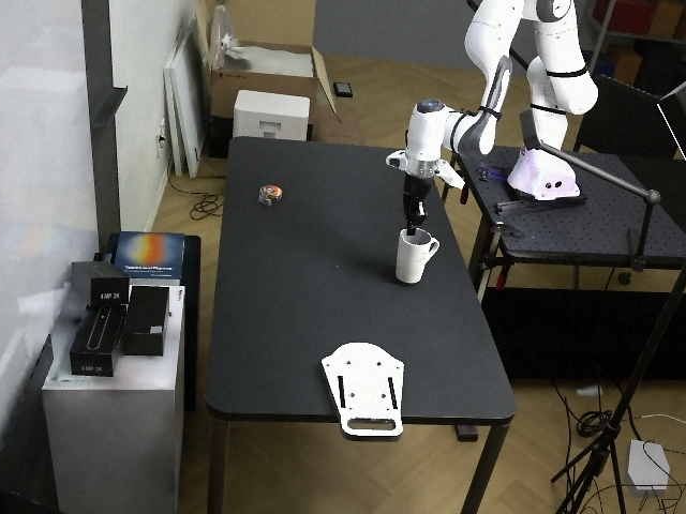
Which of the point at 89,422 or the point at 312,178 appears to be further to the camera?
the point at 312,178

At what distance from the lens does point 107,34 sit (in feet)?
7.634

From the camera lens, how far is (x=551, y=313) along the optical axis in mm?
2804

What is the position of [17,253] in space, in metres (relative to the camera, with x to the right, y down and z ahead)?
(-0.719, -0.008, 1.653)

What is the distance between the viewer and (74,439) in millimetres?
1915

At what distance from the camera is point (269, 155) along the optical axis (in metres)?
2.505

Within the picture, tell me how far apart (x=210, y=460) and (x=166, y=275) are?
790 millimetres

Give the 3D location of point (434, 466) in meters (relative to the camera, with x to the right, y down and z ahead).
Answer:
(0.304, 0.696, 2.452)

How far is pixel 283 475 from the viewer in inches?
92.40

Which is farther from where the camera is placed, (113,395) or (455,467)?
(455,467)

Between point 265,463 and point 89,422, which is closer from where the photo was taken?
point 89,422

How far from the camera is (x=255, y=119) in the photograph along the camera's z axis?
341.3 cm

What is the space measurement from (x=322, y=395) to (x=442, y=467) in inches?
39.40

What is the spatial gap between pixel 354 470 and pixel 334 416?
0.899 meters

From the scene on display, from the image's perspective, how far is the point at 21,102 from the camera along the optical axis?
160.2cm

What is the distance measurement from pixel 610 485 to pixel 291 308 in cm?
136.6

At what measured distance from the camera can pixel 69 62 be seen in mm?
1932

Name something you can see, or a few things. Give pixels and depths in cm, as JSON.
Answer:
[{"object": "silver metal mounting plate", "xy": [369, 393], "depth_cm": 160.9}, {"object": "black box", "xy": [148, 320], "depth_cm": 193.8}, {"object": "white mug", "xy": [414, 252], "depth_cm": 190.4}]
